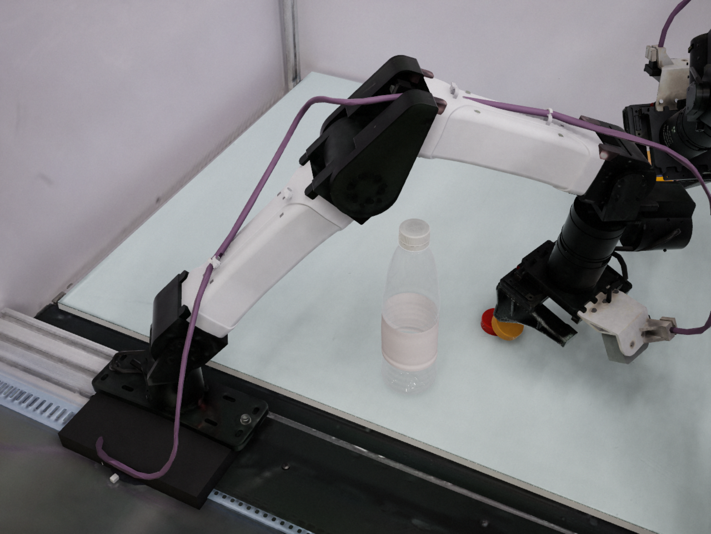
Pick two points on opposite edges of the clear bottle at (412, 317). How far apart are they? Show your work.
Physical size ≈ 6.3 cm
Edges: (381, 316), (439, 318)
Size in pixels = √((439 - 381)² + (318 - 316)²) = 58 px
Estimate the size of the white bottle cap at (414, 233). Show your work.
Physical size ≈ 3.5 cm
Edges: (413, 251), (415, 218)
Size in pixels = √((415 - 413)² + (251 - 218)²) = 33 px
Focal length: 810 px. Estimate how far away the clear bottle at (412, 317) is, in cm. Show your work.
Distance = focal length · physical size / size in pixels = 810 · 6.3 / 58 = 88.0 cm
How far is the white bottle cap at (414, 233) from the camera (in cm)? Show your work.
Distance = focal length · physical size / size in pixels = 810 · 3.5 / 33 = 85.9 cm
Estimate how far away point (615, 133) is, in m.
0.734
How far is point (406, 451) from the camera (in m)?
0.913
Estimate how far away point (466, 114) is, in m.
0.704
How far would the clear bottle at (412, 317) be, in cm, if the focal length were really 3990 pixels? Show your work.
Distance = focal length · physical size / size in pixels = 3990 · 6.3 / 58 = 433.4 cm
